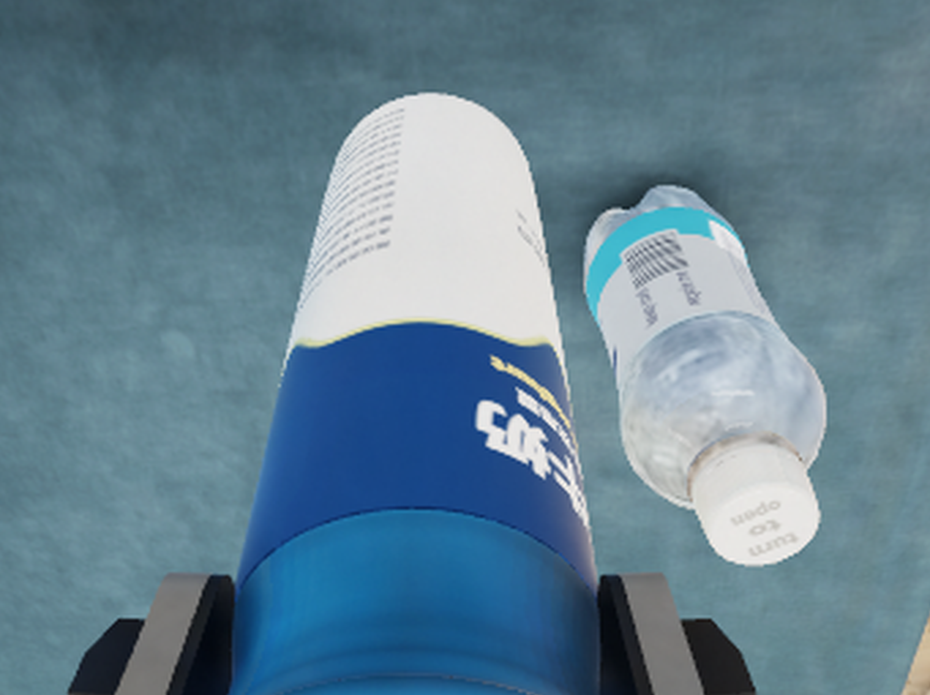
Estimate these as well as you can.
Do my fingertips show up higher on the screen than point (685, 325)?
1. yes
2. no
2
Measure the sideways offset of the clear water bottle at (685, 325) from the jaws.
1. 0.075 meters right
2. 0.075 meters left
1
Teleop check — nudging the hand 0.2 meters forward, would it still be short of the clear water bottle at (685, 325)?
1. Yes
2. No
2
